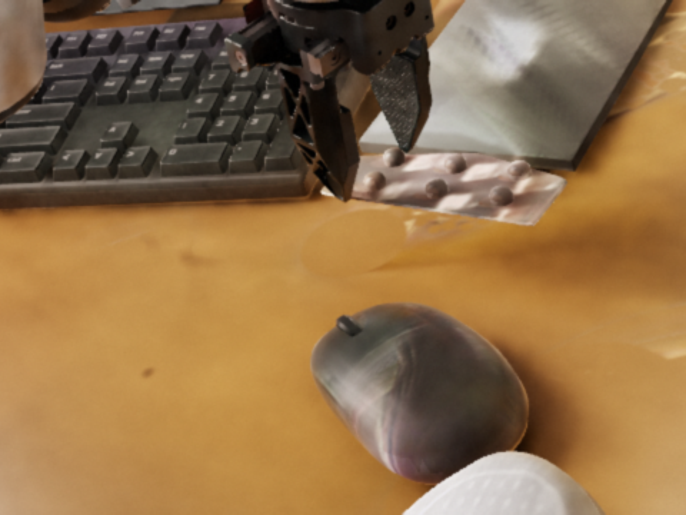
the pill blister pack at <423, 179> camera depth - 27.0 in
the computer mouse at <398, 409> or the point at <177, 105> in front - the computer mouse at <398, 409>
shallower of the point at <378, 361> and the point at <475, 67> - the point at <378, 361>
the point at <623, 59> z-depth - 31.5 in
